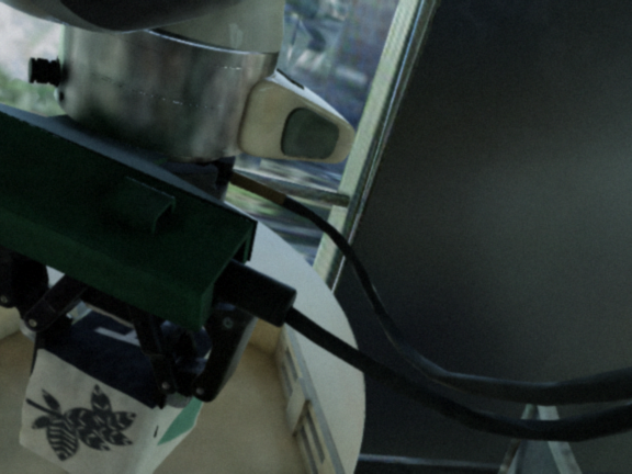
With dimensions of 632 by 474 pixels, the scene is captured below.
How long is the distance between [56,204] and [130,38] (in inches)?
2.65

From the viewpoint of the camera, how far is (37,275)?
33.2 cm

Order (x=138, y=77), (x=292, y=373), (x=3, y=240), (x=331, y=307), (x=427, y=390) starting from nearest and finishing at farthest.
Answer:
(x=427, y=390)
(x=3, y=240)
(x=138, y=77)
(x=292, y=373)
(x=331, y=307)

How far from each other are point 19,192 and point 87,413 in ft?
0.604

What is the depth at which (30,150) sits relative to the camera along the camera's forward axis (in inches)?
7.65

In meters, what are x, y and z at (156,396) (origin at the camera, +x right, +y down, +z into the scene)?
(-0.085, 0.086, 0.311)

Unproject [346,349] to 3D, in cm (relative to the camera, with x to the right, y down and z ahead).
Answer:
(0.9, 3.5, 17.6)

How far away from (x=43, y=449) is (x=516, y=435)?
30.4cm

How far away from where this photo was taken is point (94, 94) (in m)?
0.219

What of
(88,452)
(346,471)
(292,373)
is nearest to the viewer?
(88,452)

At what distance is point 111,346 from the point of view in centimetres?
33.5

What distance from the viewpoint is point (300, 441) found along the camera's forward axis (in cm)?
54.9

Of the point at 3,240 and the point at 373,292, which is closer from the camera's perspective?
the point at 3,240

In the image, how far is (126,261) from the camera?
0.171 m

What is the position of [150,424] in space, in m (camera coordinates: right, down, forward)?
(-0.089, 0.102, 0.315)

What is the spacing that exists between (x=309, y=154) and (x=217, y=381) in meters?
0.124

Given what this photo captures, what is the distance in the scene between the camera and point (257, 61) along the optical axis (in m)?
0.229

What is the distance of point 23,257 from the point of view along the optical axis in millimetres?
313

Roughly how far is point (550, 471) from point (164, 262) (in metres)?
0.775

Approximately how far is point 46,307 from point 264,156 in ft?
0.487

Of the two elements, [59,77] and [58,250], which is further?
[59,77]

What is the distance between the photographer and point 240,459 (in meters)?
0.519

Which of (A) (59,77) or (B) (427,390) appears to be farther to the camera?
(A) (59,77)
